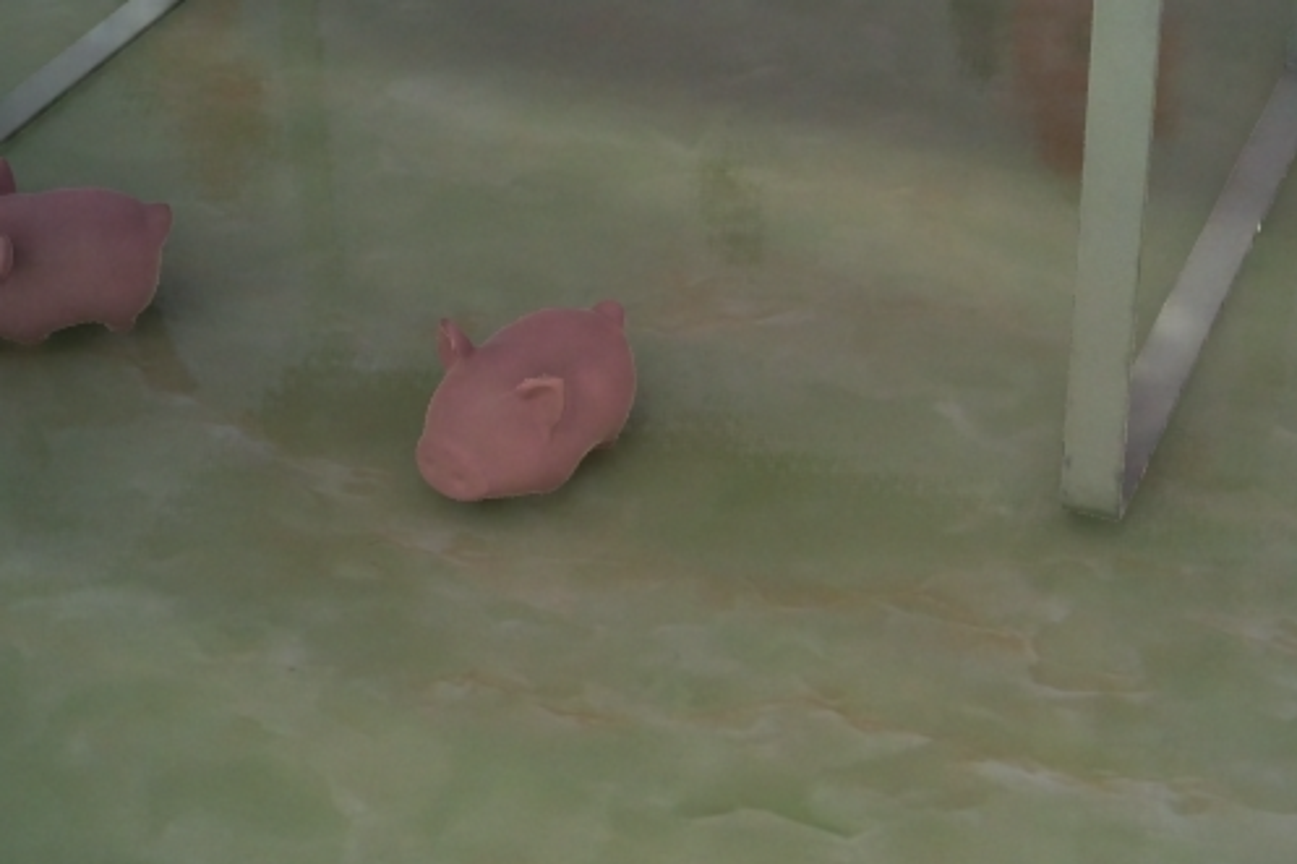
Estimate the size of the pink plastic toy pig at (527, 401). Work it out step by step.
True span ≈ 4.1 cm
Edges: (428, 413), (633, 390)
Span in the image = √((633 - 428)² + (413 - 390)²) = 206 px
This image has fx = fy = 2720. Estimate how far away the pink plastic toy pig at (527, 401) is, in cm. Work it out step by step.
Depth = focal length · true span / span in the image = 2720 · 4.1 / 206 = 54.1 cm
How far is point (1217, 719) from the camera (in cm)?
47.8
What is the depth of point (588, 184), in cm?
62.7
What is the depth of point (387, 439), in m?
0.54
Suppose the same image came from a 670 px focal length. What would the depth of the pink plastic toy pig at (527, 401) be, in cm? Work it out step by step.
Depth = focal length · true span / span in the image = 670 · 4.1 / 206 = 13.3 cm
